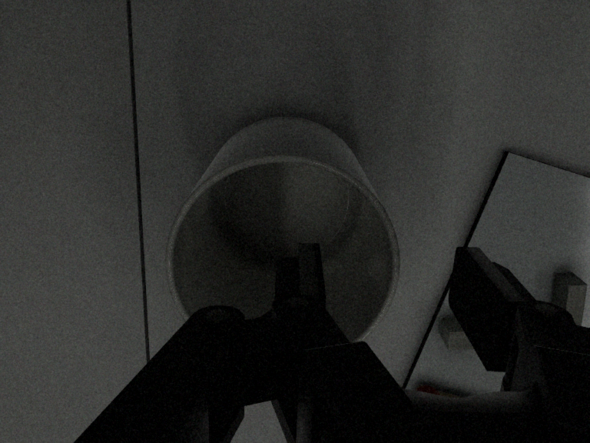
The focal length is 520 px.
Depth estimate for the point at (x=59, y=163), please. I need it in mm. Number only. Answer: 266
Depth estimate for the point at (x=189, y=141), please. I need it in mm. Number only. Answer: 263
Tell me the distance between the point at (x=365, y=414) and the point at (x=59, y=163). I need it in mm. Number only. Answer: 234
